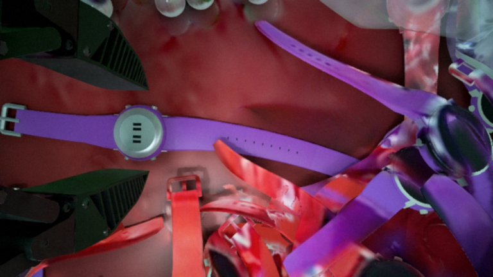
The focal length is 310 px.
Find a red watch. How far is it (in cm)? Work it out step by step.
Pixel: (190, 226)
Endpoints: (172, 227), (200, 225)
Span in pixels = √((200 − 172)² + (227 − 225)²) = 28 px
Physical span ≈ 1.7 cm
Distance from the camera = focal length × physical span / span in pixels = 310 × 1.7 / 28 = 18.8 cm
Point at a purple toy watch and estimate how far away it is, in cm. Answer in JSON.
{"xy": [120, 131], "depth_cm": 19.7}
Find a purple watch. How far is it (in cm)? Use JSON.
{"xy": [486, 81], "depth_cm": 14.4}
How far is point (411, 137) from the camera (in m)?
0.18
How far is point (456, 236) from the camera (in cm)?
13.5
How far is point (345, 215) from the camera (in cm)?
16.4
